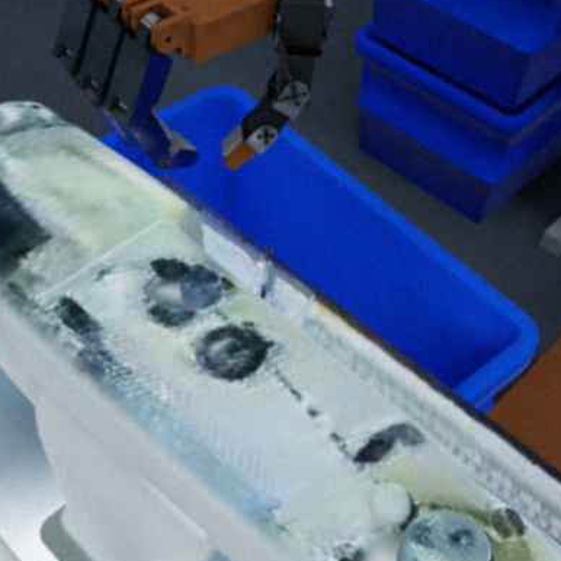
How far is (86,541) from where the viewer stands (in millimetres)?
529

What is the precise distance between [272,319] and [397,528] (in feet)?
0.38

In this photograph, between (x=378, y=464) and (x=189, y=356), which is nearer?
(x=378, y=464)

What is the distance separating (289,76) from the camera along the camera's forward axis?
26.05 inches

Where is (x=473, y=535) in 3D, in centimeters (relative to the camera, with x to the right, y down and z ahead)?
(7.2, 9.5, 29.8)

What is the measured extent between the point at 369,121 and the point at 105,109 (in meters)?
1.21

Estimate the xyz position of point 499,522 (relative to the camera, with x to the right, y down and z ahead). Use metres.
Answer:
(0.086, 0.095, 0.316)

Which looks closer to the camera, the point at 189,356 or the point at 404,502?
the point at 404,502

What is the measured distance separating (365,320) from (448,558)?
0.71 metres

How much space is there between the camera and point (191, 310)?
0.38 m

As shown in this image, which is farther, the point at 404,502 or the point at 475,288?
the point at 475,288

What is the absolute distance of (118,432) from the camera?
0.36m

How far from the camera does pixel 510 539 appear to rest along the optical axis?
31.3cm

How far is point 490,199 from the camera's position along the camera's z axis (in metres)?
1.71

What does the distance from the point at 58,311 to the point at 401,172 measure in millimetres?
1528

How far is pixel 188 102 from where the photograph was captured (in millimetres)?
1003

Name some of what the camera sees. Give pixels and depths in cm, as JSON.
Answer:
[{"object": "white sewing machine", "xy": [194, 539], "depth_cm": 37.6}]

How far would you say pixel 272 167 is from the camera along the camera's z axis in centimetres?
101.3
